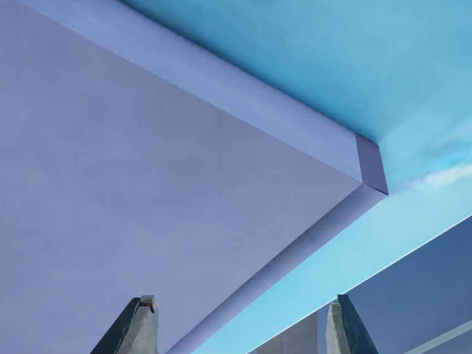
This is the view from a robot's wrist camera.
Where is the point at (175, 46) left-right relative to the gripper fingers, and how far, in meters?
0.025 m left
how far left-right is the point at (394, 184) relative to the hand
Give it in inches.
2.4 in right
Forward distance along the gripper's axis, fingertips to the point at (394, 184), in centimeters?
8.0 cm
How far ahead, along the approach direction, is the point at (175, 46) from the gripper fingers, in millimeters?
77 mm
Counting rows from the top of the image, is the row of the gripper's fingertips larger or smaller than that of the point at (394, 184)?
larger
